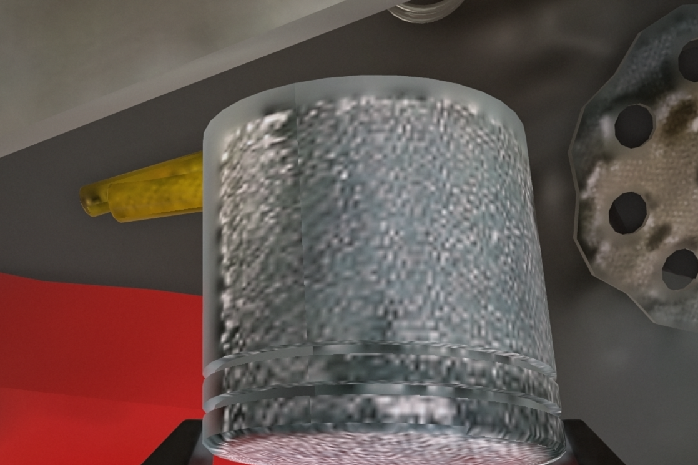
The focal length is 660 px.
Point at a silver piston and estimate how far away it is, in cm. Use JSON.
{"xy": [367, 292], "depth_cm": 9.6}
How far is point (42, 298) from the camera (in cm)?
23.6
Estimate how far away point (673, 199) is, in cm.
25.1
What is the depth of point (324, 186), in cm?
10.3
